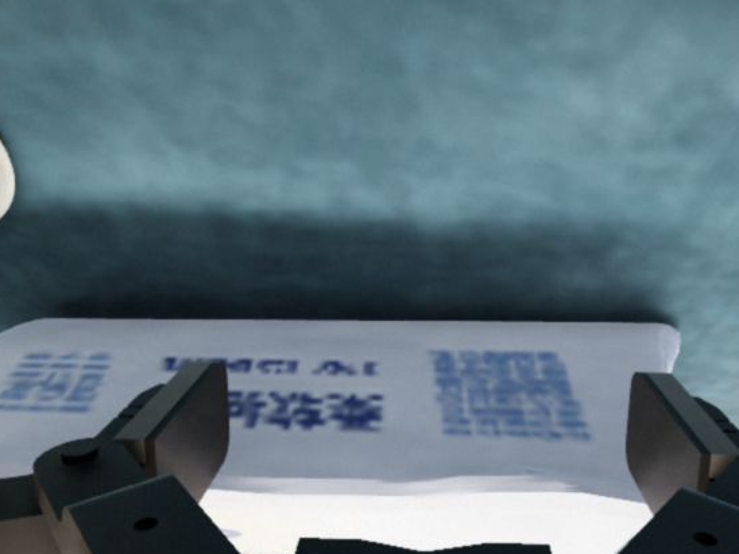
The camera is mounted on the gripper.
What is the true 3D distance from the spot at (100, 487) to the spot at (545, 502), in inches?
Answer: 3.9
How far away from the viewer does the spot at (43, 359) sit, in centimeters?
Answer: 20.4
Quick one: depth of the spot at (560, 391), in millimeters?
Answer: 187
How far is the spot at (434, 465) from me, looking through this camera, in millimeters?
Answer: 161
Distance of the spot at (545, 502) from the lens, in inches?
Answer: 6.1
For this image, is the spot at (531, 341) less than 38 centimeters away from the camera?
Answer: Yep.
